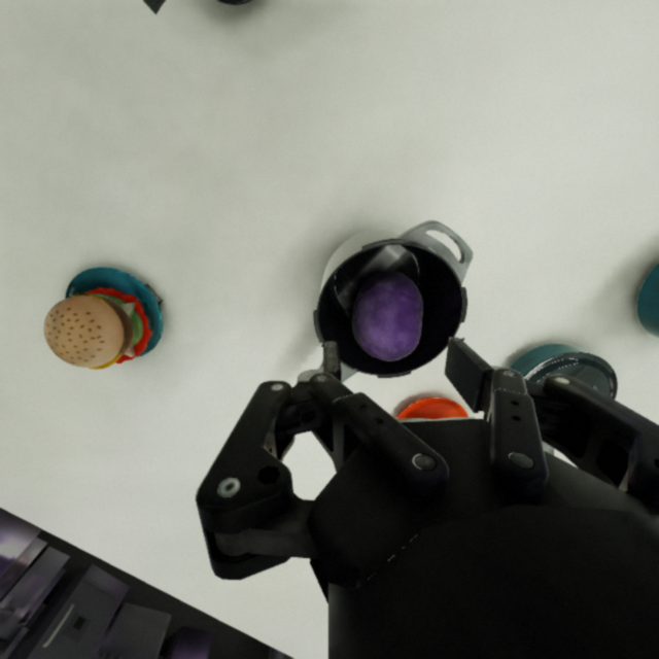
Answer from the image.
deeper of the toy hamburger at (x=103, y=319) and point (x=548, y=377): The toy hamburger at (x=103, y=319)
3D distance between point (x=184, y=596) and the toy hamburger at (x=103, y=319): 49.8cm
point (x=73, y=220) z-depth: 28.7cm
